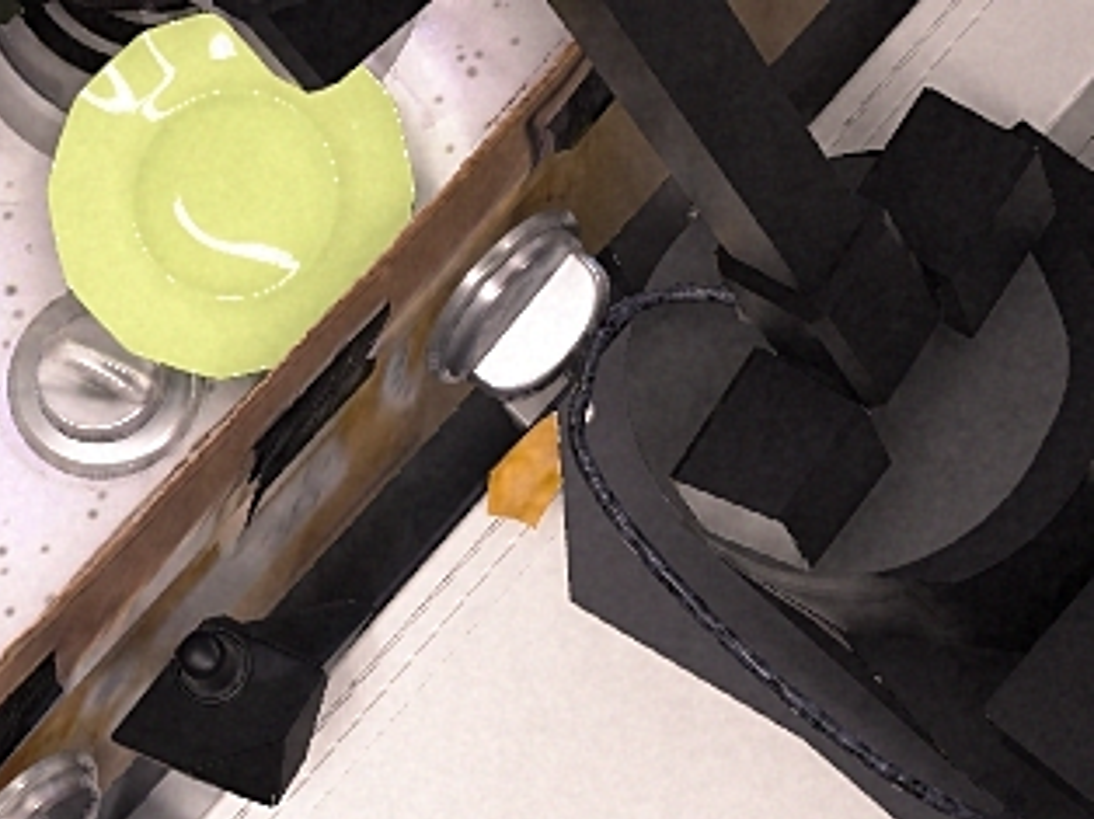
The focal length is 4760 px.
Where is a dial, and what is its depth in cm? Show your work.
Location: (99, 367)
Endpoints: (41, 347), (146, 422)
Apparent span = √((146 − 41)² + (422 − 347)²) = 129 px
True span ≈ 3.3 cm
Depth = focal length × true span / apparent span = 4760 × 3.3 / 129 = 121.8 cm
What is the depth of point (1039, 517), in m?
1.029
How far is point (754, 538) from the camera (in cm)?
102.5
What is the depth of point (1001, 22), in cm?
116.2
